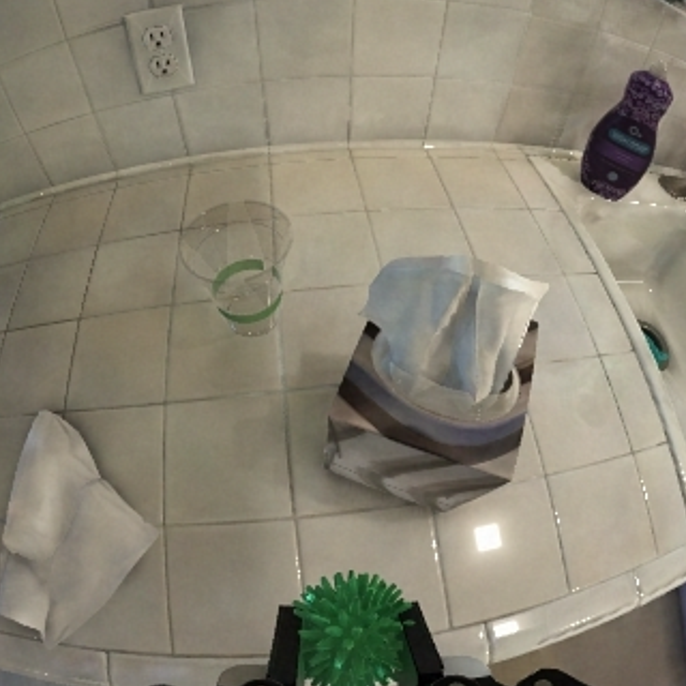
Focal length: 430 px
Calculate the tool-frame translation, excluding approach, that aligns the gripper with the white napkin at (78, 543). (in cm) left: 22.3 and down: 7.9
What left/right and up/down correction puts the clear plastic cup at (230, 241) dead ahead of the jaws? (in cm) left: 9.5 and up: 18.8
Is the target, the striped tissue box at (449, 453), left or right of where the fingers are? right
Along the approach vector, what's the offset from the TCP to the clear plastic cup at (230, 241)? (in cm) 26.3
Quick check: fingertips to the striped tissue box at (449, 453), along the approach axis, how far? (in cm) 10.8
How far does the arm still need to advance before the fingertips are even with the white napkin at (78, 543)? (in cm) 19.1
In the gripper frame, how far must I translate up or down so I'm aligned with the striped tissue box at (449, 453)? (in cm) up: 3.1
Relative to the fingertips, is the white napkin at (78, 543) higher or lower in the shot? higher
